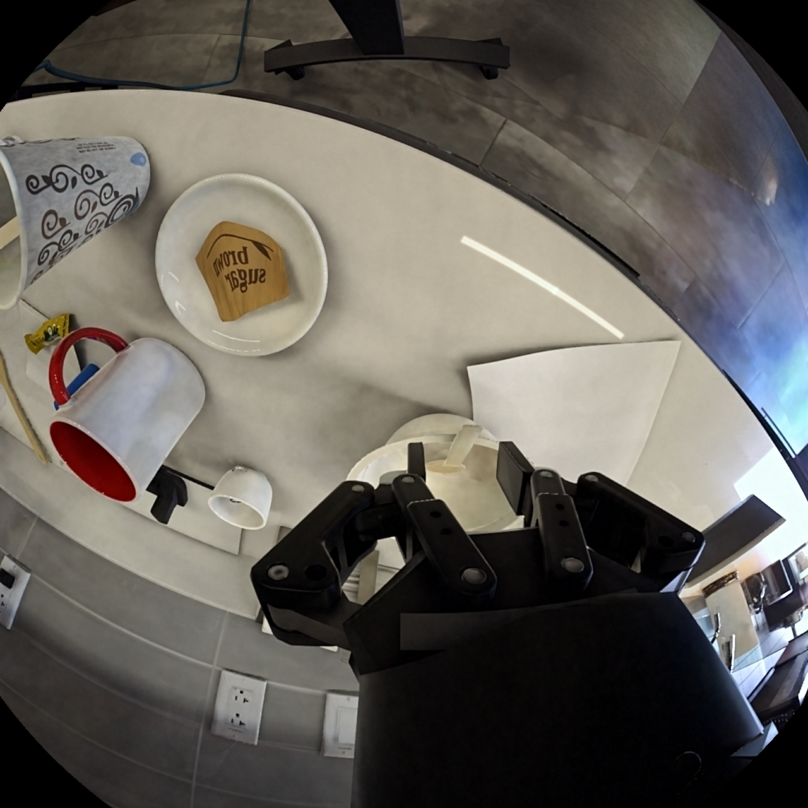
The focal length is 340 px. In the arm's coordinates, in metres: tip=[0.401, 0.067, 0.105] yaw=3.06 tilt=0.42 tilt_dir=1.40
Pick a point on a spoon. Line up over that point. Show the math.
Spoon: pixel (471, 432)
Going straight down, the gripper lands at: (449, 361)
Error right in the picture ≈ 0.008 m
Error up in the picture ≈ 0.003 m
Picture right, in the arm's axes = (cos(yaw), sin(yaw)) = (cos(3.06), sin(3.06)) = (-0.997, 0.082)
Picture up, in the arm's axes = (-sin(yaw), cos(yaw)) = (-0.082, -0.997)
Move = error right * picture right + error up * picture up = 0.008 * (-0.997, 0.082) + 0.003 * (-0.082, -0.997) = (-0.008, -0.002) m
Goal = tip + move = (0.401, 0.067) + (-0.008, -0.002) = (0.393, 0.065) m
Distance to move = sqrt((-0.008)^2 + (-0.002)^2) = 0.008 m
Lined up to begin with (within 0.02 m)? 0.008 < 0.02, so yes
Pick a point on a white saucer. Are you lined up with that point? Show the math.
White saucer: pixel (264, 330)
Going straight down, the gripper lands at: (449, 361)
Error right in the picture ≈ -0.124 m
Error up in the picture ≈ 0.033 m
Picture right, in the arm's axes = (cos(yaw), sin(yaw)) = (cos(3.06), sin(3.06)) = (-0.997, 0.082)
Picture up, in the arm's axes = (-sin(yaw), cos(yaw)) = (-0.082, -0.997)
Move = error right * picture right + error up * picture up = -0.124 * (-0.997, 0.082) + 0.033 * (-0.082, -0.997) = (0.121, -0.043) m
Goal = tip + move = (0.401, 0.067) + (0.121, -0.043) = (0.522, 0.024) m
Distance to move = sqrt(0.121^2 + (-0.043)^2) = 0.128 m
Lined up (within 0.02 m)? 0.128 >= 0.02, so no
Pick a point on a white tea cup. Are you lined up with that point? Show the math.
White tea cup: pixel (239, 484)
Going straight down, the gripper lands at: (449, 361)
Error right in the picture ≈ -0.189 m
Error up in the picture ≈ -0.118 m
Picture right, in the arm's axes = (cos(yaw), sin(yaw)) = (cos(3.06), sin(3.06)) = (-0.997, 0.082)
Picture up, in the arm's axes = (-sin(yaw), cos(yaw)) = (-0.082, -0.997)
Move = error right * picture right + error up * picture up = -0.189 * (-0.997, 0.082) + (-0.118) * (-0.082, -0.997) = (0.198, 0.102) m
Goal = tip + move = (0.401, 0.067) + (0.198, 0.102) = (0.599, 0.169) m
Distance to move = sqrt(0.198^2 + 0.102^2) = 0.223 m
Lined up (within 0.02 m)? 0.223 >= 0.02, so no
